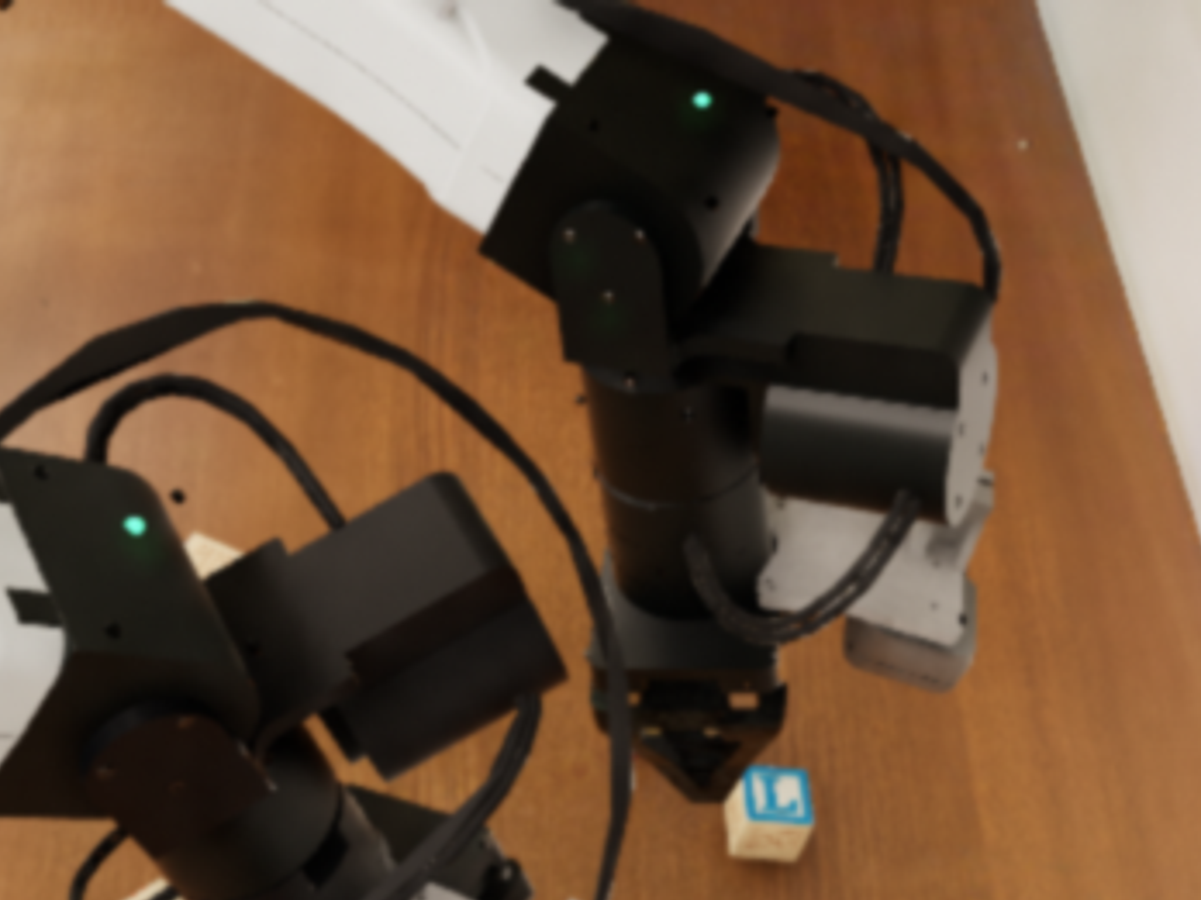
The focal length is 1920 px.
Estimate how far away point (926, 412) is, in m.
0.567
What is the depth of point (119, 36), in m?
1.181
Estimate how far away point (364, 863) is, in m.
0.547
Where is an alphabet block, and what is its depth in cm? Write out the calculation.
Location: (760, 794)
Endpoints: (769, 765), (769, 858)
Size in pixels = 858 - 765 = 93 px
Real size ≈ 4.1 cm
Distance = focal length × real size / size in pixels = 1920 × 4.1 / 93 = 84.6 cm
